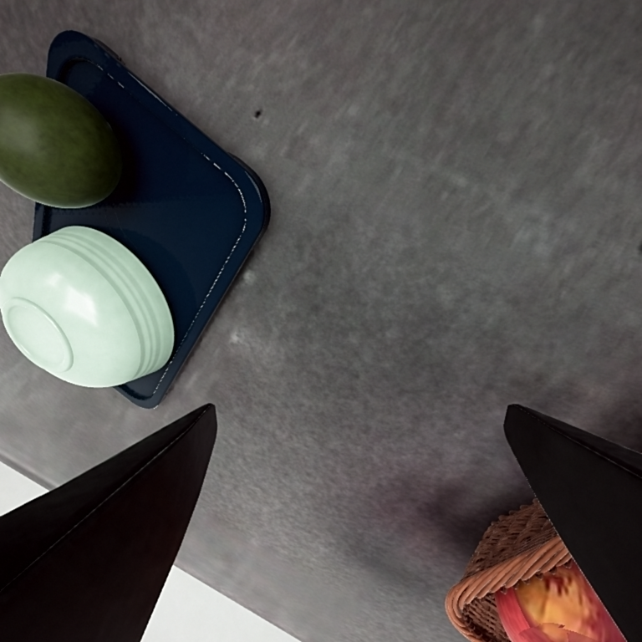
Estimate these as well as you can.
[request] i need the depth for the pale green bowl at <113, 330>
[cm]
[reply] Maybe 21.2 cm.
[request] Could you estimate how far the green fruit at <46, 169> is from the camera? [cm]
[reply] I'd estimate 15.5 cm.
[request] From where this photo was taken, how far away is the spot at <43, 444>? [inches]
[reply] 17.8 in or so.
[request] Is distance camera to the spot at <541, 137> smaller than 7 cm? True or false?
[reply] false
